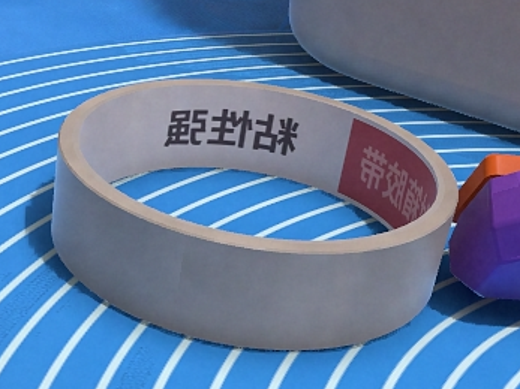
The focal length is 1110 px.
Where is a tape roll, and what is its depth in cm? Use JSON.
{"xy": [96, 148], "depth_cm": 25.6}
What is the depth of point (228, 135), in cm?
27.7
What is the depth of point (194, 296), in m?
0.209
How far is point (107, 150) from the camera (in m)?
0.261
